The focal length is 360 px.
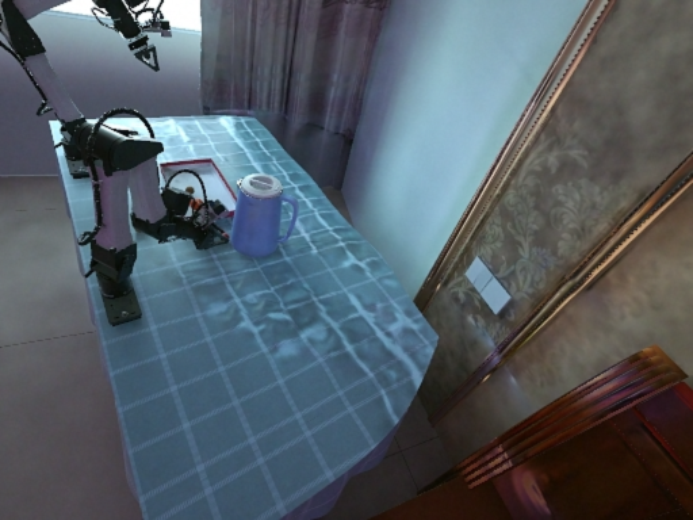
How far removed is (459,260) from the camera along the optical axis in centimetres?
124.5

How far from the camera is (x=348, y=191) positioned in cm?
240.0

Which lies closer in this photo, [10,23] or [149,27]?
[10,23]

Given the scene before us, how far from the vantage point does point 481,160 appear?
1143 mm

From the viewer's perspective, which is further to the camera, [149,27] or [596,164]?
[149,27]

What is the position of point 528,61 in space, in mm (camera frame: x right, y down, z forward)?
(487, -531, 963)

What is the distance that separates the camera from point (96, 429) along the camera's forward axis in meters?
1.218

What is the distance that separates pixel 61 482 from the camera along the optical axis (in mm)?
1102

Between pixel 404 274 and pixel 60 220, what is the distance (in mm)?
1722

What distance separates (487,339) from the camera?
1167 mm

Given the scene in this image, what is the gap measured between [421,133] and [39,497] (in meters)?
1.785

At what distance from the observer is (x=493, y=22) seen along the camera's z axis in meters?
1.091

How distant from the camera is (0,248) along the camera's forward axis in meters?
1.613

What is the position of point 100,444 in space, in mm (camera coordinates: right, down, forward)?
(-813, 612, 1191)

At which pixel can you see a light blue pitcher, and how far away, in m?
[260, 205], 0.991 m

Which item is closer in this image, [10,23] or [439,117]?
[10,23]

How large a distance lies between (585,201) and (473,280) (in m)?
0.424

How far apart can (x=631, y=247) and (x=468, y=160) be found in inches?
22.32
